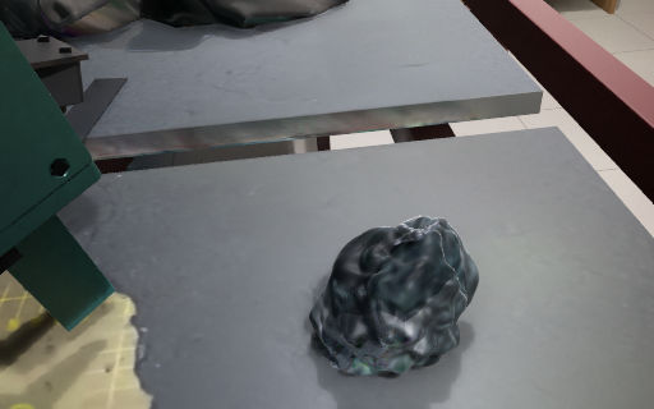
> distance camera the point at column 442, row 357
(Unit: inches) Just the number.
9.5
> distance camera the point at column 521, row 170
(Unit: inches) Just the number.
13.6
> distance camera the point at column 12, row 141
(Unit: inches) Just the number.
5.6
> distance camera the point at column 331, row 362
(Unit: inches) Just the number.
9.5
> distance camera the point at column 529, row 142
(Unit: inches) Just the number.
14.5
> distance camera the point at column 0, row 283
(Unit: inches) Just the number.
11.5
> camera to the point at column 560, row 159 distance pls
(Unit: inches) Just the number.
13.8
